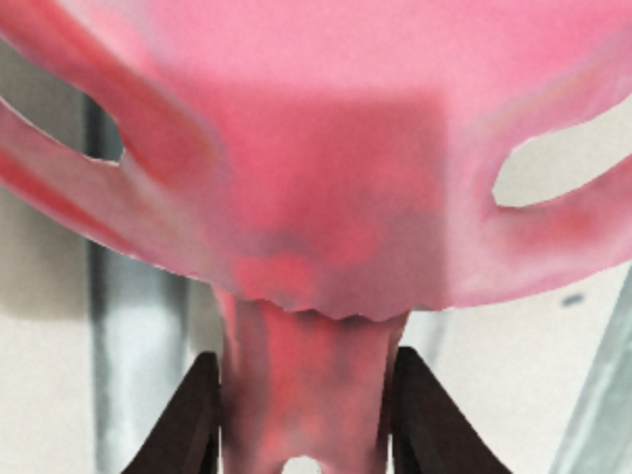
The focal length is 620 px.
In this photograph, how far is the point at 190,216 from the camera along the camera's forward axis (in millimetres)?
102

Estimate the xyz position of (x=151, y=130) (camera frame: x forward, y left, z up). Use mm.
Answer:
(98, 26, 16)

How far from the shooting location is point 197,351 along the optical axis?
0.157 m

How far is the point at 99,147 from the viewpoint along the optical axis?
13.8 centimetres

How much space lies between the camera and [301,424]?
0.112m

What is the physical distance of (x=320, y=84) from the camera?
0.294 feet

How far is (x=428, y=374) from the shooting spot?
0.105 meters

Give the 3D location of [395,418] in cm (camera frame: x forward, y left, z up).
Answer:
(11.6, -1.5, -3.5)

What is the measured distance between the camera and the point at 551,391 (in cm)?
16.7

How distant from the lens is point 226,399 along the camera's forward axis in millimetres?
116

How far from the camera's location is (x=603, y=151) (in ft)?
0.473

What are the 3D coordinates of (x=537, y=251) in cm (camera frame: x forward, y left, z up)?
(10.1, -3.5, -0.3)
